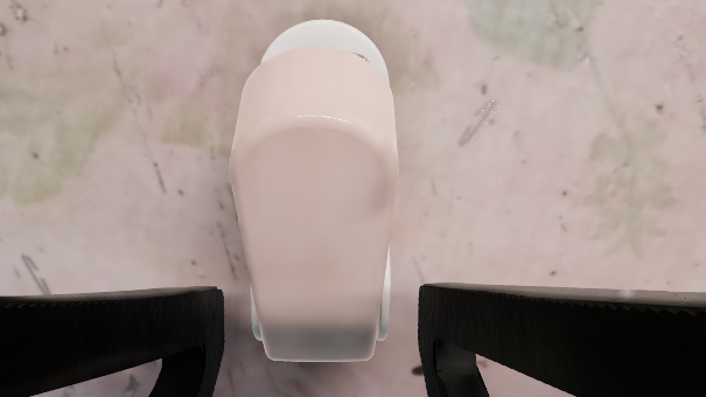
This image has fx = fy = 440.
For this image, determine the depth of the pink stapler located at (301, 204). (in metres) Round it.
The camera is 0.05 m from the pink stapler located at (301, 204).
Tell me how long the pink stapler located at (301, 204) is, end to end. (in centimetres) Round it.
Looks like 6 cm.
